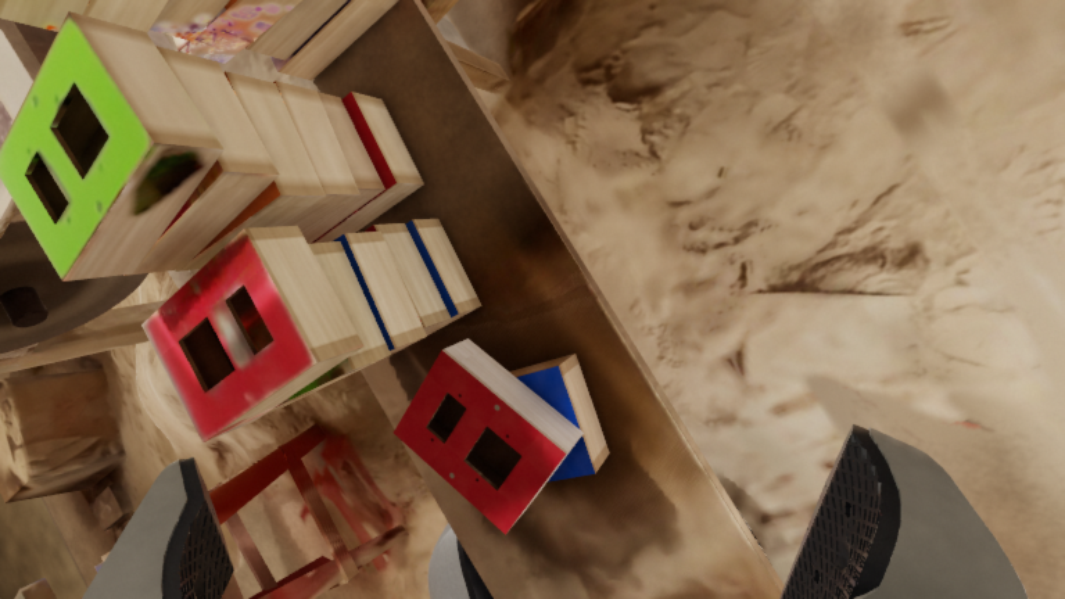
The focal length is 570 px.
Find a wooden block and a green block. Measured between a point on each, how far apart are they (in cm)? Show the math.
Wooden block: pixel (469, 443), depth ≈ 40.3 cm
Green block: pixel (97, 94), depth ≈ 27.6 cm
Difference in the image plane ≈ 26.0 cm
Depth difference = 40.3 - 27.6 = 12.7 cm
Total distance = sqrt(difference in the image plane^2 + depth difference^2) = sqrt(26.0^2 + 12.7^2) = 28.9 cm
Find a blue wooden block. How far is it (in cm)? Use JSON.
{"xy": [576, 408], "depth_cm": 41.3}
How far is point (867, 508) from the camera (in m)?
0.09
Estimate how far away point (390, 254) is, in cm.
40.4
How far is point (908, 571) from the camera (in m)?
0.07
